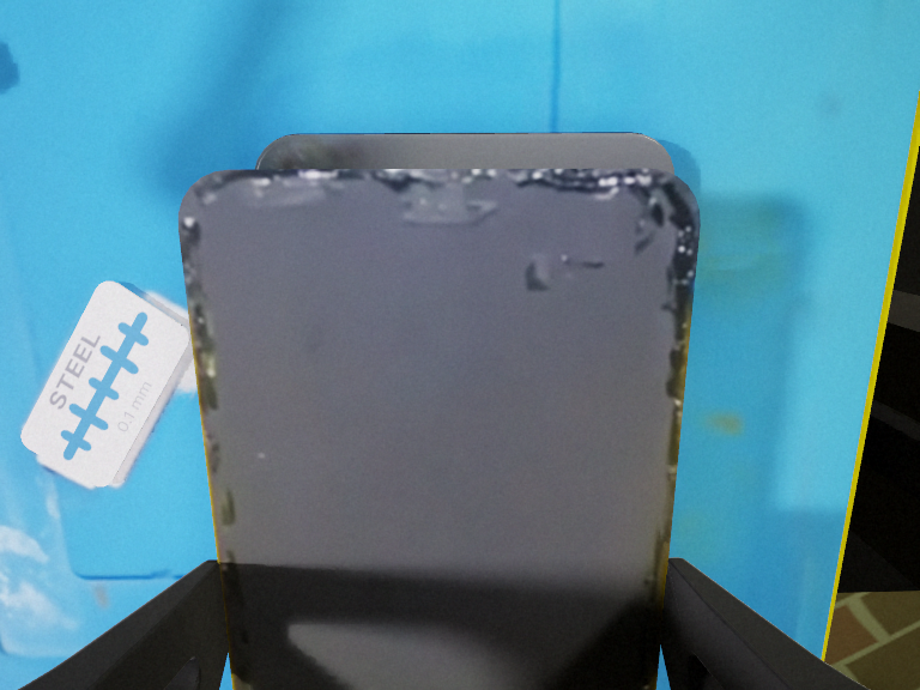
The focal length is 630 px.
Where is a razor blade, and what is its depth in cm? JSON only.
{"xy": [98, 387], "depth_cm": 12.6}
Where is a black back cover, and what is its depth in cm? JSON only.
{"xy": [338, 314], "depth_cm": 9.2}
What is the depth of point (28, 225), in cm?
12.0
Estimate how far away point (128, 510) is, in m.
0.14
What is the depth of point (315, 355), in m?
0.09
